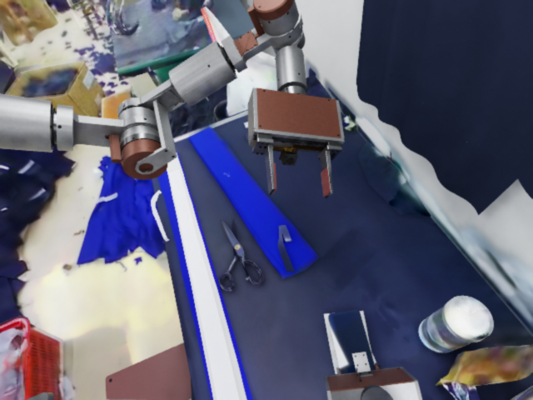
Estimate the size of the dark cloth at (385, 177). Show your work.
Actual size ≈ 29.4 cm
Edges: (359, 152), (423, 215)
Size in the image = √((423 - 359)² + (215 - 152)²) = 90 px
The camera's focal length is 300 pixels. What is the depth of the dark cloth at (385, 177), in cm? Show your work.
Distance from the camera = focal length × actual size / size in the image = 300 × 29.4 / 90 = 98.0 cm
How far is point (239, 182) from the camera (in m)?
1.040
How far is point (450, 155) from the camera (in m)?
0.666
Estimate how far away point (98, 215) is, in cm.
202.8
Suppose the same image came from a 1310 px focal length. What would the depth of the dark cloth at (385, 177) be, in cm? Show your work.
Distance from the camera = focal length × actual size / size in the image = 1310 × 29.4 / 90 = 427.9 cm
